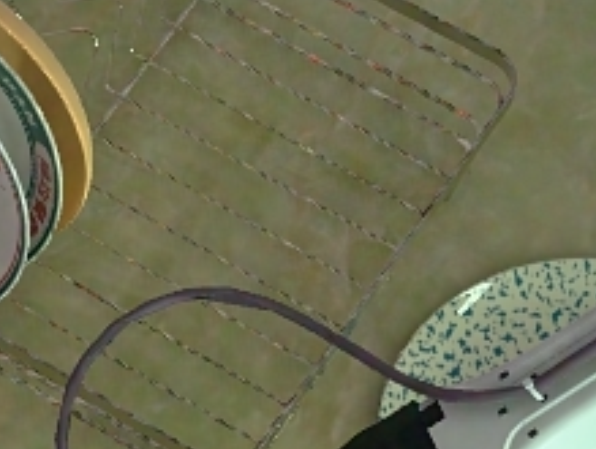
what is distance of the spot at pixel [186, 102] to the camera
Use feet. 8.0 ft
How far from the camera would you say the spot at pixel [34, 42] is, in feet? 7.3 ft
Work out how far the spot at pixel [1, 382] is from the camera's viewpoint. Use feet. 7.6 ft
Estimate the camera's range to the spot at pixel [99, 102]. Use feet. 7.9 ft
